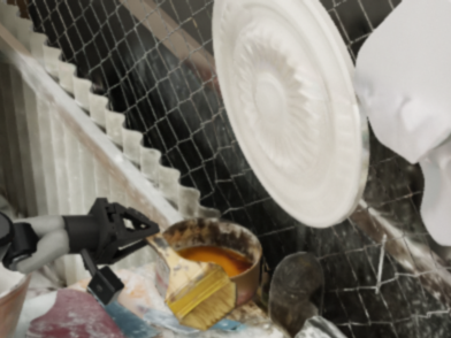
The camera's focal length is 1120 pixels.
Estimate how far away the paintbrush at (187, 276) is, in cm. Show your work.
Real span ≈ 16.3 cm
Edges: (156, 233), (219, 320)
Span in pixels = √((219 - 156)² + (320 - 233)²) = 107 px
Distance = focal length · real span / span in pixels = 1120 · 16.3 / 107 = 170.6 cm
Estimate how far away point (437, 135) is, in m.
1.382
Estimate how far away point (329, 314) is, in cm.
234.1
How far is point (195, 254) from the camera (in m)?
2.031
